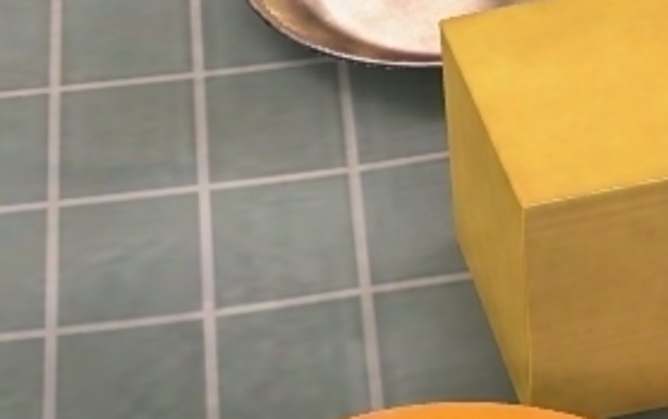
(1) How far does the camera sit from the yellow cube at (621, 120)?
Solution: Approximately 64.7 centimetres.
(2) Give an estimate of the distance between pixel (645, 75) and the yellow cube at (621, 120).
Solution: Approximately 1.7 centimetres.
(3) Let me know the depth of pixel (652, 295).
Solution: Approximately 65.3 centimetres.
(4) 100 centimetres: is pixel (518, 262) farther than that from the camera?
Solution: No.
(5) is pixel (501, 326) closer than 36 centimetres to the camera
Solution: No.
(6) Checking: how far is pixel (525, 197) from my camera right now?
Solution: Approximately 63.0 centimetres.
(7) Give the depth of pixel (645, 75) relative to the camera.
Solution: Approximately 65.9 centimetres.
